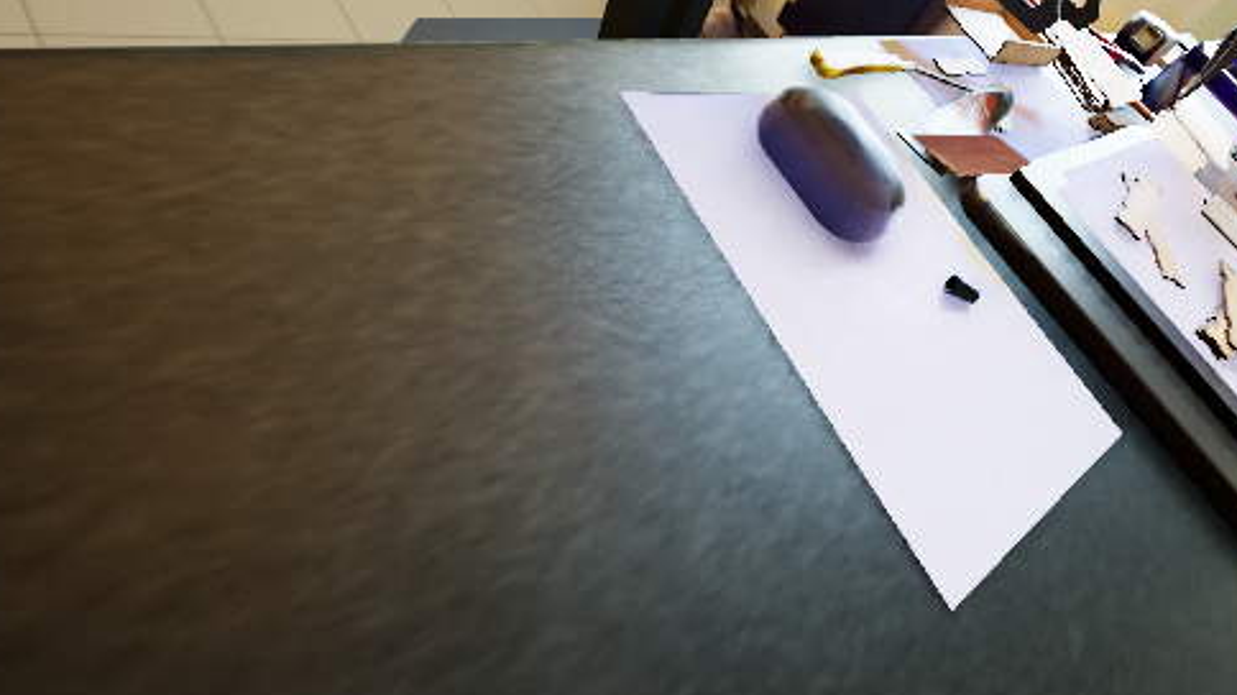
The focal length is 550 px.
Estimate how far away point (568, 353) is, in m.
0.210
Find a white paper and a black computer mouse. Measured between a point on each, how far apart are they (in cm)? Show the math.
White paper: at (964, 417), depth ≈ 29.0 cm
Black computer mouse: at (852, 195), depth ≈ 29.7 cm
Difference in the image plane ≈ 13.2 cm
Depth difference = 29.7 - 29.0 = 0.7 cm
Straight-line distance = √(difference in the image plane² + depth difference²) = √(13.2² + 0.7²) = 13.2 cm
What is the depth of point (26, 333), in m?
0.145
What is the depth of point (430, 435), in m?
0.176
